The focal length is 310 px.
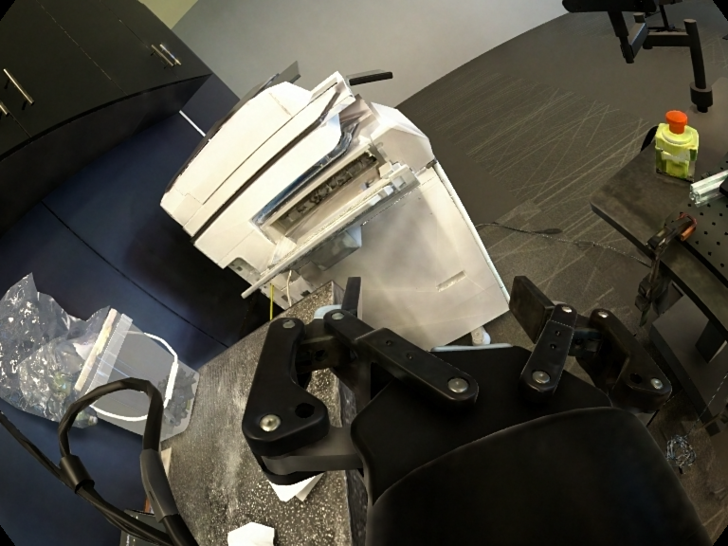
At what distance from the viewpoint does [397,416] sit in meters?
0.07

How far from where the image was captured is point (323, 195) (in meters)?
0.78

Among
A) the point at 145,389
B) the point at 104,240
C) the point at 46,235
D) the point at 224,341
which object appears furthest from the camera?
the point at 224,341

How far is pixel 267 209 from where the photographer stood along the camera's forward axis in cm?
76.3

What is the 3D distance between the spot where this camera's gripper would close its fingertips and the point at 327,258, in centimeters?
57.8

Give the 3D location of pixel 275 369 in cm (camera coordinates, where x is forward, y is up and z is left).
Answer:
(8.9, -3.0, 2.8)

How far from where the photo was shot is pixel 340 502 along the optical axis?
24.6cm

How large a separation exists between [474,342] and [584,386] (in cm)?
117.3

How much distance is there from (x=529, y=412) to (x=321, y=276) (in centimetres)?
86.8

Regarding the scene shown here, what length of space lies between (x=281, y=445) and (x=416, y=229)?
2.670 ft

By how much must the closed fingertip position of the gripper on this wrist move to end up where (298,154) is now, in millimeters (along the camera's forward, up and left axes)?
(494, 284, 196)

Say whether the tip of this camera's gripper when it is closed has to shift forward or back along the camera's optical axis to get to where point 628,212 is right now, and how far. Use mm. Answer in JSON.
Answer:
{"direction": "forward", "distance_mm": 167}

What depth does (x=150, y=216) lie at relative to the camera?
94.0 centimetres

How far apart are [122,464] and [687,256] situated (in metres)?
1.13

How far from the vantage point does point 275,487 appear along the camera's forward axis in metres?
0.26

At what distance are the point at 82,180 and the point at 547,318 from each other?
1243 mm

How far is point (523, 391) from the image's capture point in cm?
7.4

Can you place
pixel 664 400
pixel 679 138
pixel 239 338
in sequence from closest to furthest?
pixel 664 400, pixel 679 138, pixel 239 338

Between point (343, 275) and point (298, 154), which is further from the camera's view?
point (343, 275)

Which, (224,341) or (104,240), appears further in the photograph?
(224,341)

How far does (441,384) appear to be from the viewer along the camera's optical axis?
0.08 meters

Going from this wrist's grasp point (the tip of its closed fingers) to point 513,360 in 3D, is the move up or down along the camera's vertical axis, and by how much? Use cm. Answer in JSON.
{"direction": "down", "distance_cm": 2.4}

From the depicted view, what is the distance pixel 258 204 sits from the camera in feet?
2.43

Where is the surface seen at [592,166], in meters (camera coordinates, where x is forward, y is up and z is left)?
(1.269, 0.583, -1.252)

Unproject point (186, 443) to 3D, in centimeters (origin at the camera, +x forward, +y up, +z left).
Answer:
(47.7, -34.4, 35.9)

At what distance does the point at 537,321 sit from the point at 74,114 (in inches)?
37.55

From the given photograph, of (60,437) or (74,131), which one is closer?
(60,437)
